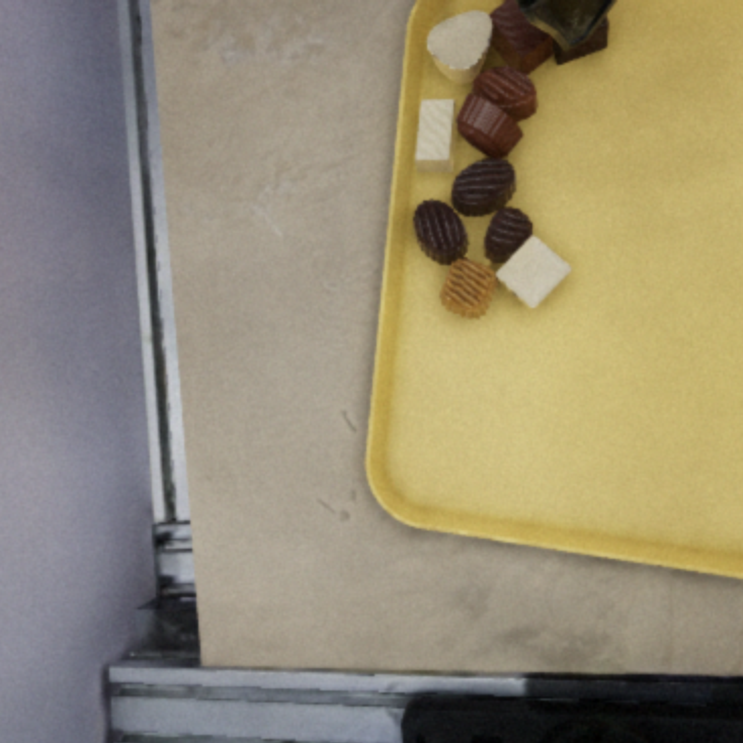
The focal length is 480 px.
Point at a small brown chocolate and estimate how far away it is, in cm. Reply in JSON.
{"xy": [499, 126], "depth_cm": 24.6}
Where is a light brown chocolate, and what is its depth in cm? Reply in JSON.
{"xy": [470, 278], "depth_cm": 25.0}
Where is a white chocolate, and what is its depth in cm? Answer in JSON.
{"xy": [442, 126], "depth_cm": 25.9}
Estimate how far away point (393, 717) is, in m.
0.27
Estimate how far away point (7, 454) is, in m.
0.26
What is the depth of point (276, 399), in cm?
29.6
